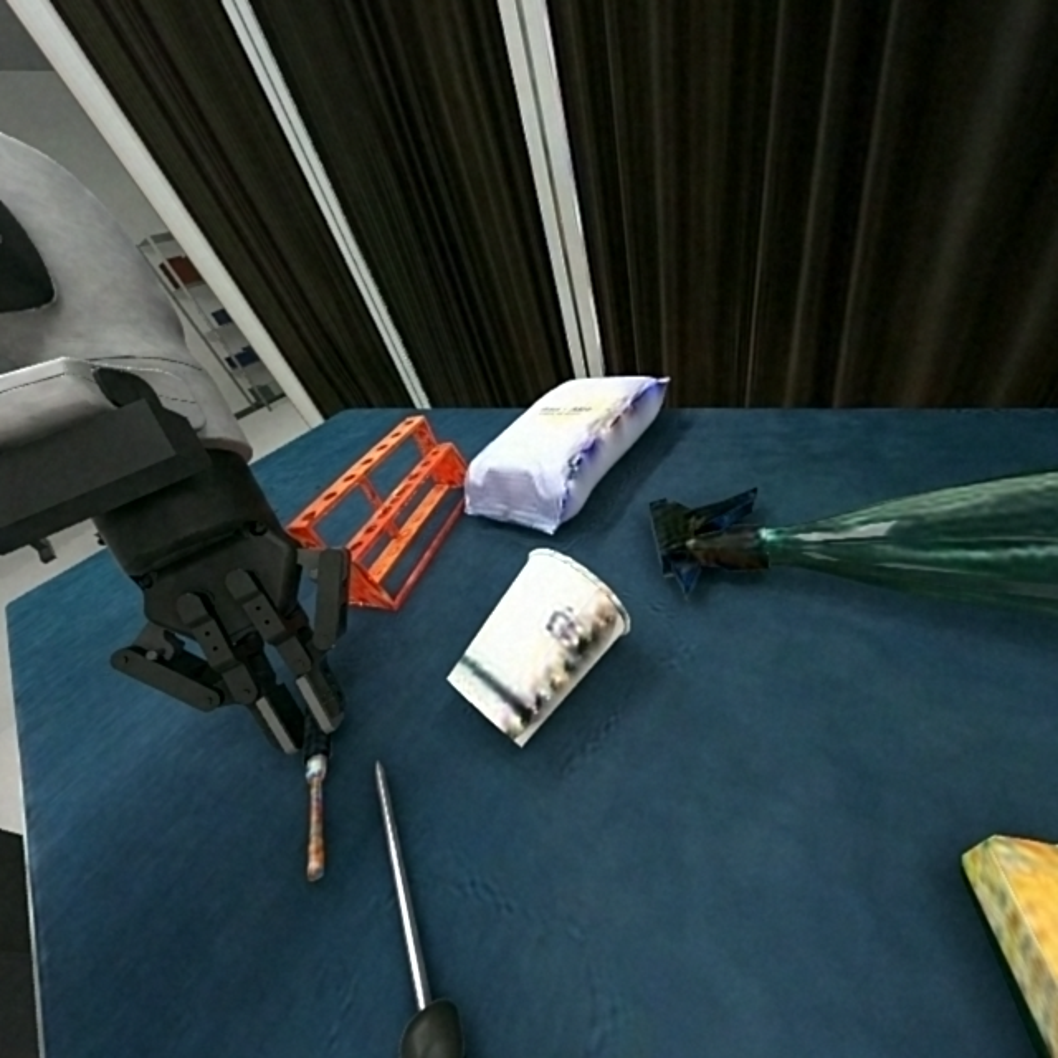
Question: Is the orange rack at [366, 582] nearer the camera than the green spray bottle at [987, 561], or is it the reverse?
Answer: The green spray bottle.

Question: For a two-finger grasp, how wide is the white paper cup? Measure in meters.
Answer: About 0.058 m.

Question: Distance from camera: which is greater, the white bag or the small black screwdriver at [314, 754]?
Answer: The white bag.

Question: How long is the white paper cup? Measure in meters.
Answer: About 0.086 m.

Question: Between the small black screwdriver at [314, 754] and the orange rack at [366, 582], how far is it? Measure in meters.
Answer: About 0.125 m.

